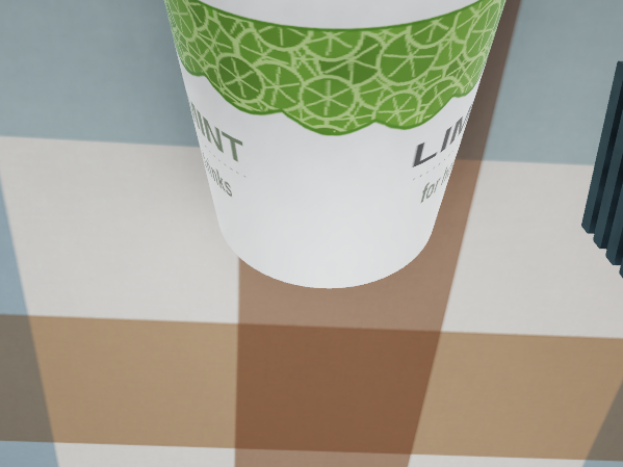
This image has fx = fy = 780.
Question: Please tell me the depth of pixel column 25, row 319 as seen from the camera.
Answer: roughly 24 cm

Question: Please tell me the depth of pixel column 207, row 295 as seen from the camera.
Answer: roughly 23 cm

Question: Please tell me the depth of pixel column 336, row 400 as seen from the camera.
Answer: roughly 27 cm

Question: Please tell me the depth of pixel column 504, row 34 as seen from the camera.
Answer: roughly 19 cm

Question: Please tell me the depth of pixel column 44, row 386 as seen from the camera.
Answer: roughly 26 cm

Question: Please tell me the depth of pixel column 242, row 361 as seen from the camera.
Answer: roughly 25 cm

